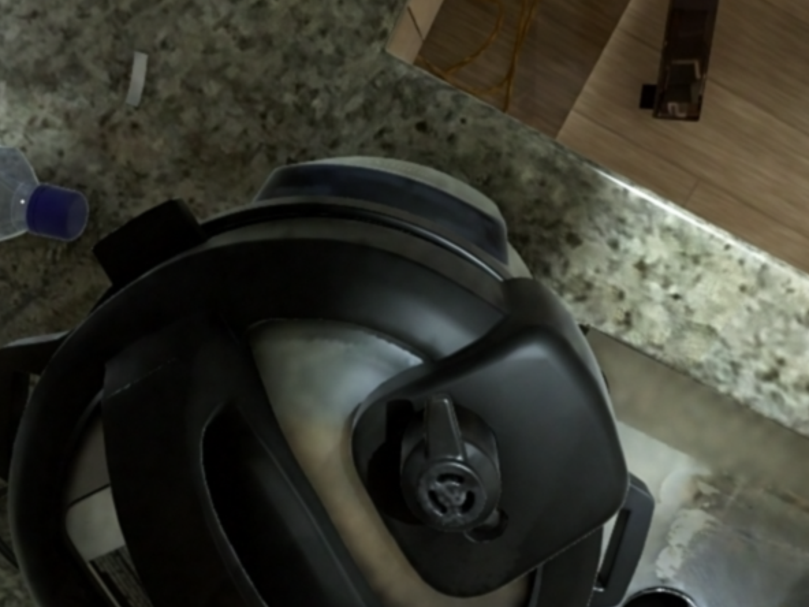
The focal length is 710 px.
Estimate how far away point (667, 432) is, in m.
0.66
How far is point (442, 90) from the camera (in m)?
0.44
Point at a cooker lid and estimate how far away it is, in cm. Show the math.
Pixel: (276, 547)
Opposite edges: (30, 397), (590, 597)
Apparent size = √((590 − 30)² + (597 − 397)²) = 595 px
True size ≈ 21.0 cm
Depth = focal length × true size ÷ apparent size = 710 × 21.0 ÷ 595 = 25.1 cm
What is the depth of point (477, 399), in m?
0.23
